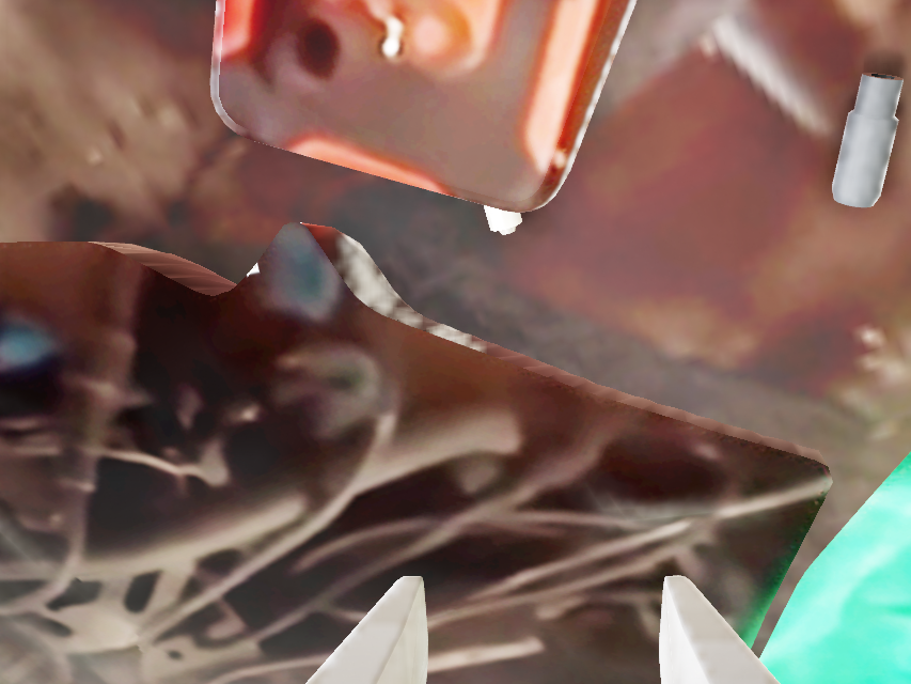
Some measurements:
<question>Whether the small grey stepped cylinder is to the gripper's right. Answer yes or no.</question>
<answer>yes</answer>
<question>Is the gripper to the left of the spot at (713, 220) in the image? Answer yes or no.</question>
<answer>yes</answer>
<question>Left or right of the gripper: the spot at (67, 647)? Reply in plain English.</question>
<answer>The spot at (67, 647) lies to the gripper's left.</answer>
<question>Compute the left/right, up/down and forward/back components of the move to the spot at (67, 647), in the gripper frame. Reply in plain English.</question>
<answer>The fingertips will meet the spot at (67, 647) after a gripper-frame move of 12.6 cm to the left, 9.4 cm down and 8.6 cm forward.</answer>
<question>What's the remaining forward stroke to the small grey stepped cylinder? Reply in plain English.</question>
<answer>Measured along the approach axis, the fingertips are short of the small grey stepped cylinder by 13.3 cm.</answer>
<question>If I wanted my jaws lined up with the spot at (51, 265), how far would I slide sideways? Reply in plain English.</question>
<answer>The lateral move that lines the hand up with the spot at (51, 265) is 11.0 cm to the left.</answer>
